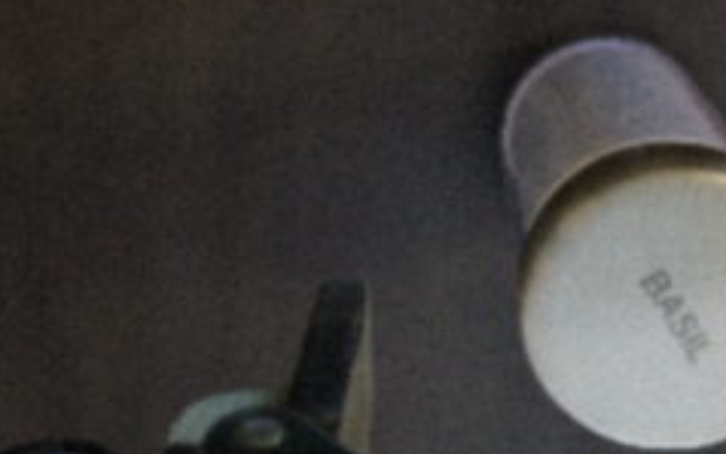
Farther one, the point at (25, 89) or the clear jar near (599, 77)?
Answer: point at (25, 89)
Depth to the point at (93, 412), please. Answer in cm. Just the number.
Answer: 28.3
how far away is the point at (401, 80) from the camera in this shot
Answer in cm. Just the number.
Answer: 24.6
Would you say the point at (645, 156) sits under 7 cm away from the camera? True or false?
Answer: false
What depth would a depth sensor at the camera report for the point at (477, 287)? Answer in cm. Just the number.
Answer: 26.3
